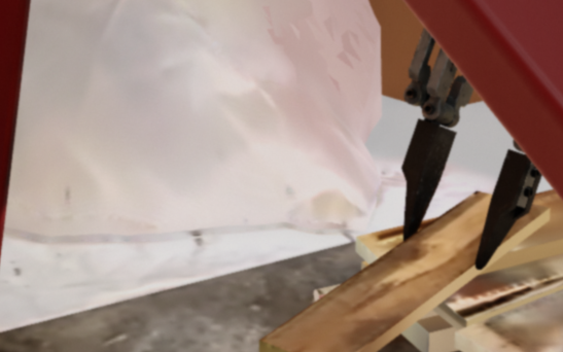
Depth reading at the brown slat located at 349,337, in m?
About 1.95 m

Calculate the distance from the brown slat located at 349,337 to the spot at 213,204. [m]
About 0.26 m

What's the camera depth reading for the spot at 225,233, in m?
About 2.20 m

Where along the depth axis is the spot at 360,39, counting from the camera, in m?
About 2.29 m

